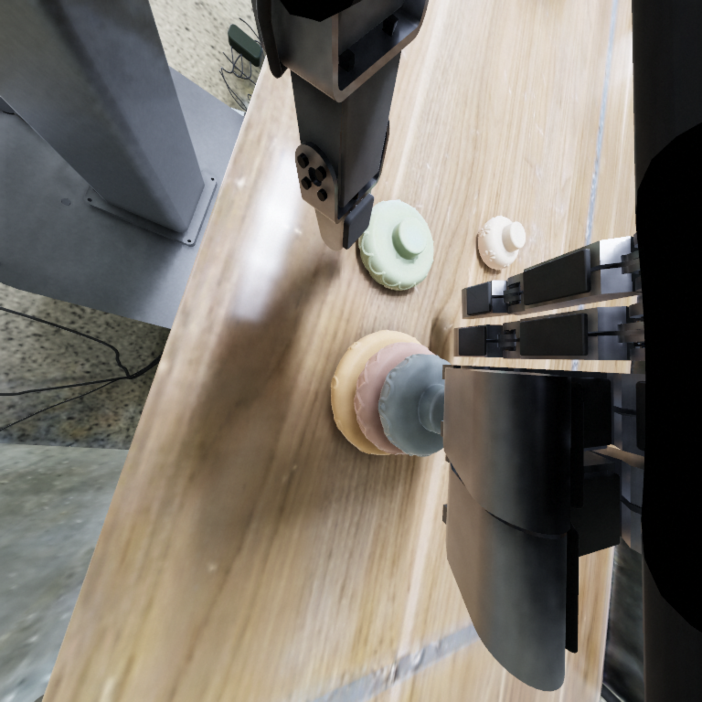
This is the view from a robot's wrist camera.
Input: Give the depth of the spot at [248, 381] relative to the camera.
Output: around 0.124 m
Input: the depth at the spot at [597, 656]?
Output: around 0.354 m
Input: Which has the larger depth value, the spot at [638, 473] or the spot at [487, 136]?
Output: the spot at [487, 136]
Input: What's the z-distance of the spot at [340, 186] from the camera?
Output: around 0.079 m
